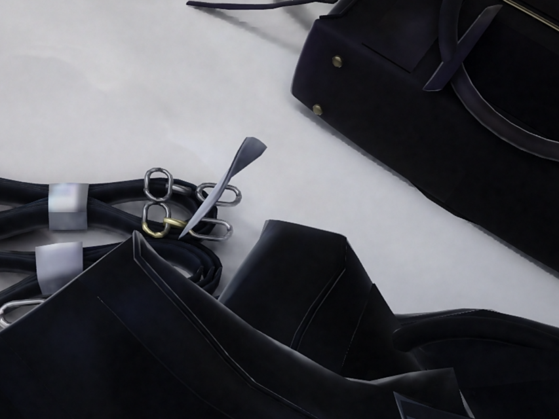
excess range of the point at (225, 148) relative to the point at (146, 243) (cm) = 17
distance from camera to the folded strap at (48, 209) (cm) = 40
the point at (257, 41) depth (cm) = 57
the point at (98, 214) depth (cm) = 41
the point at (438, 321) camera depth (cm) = 36
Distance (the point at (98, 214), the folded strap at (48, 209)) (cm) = 3
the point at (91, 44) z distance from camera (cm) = 52
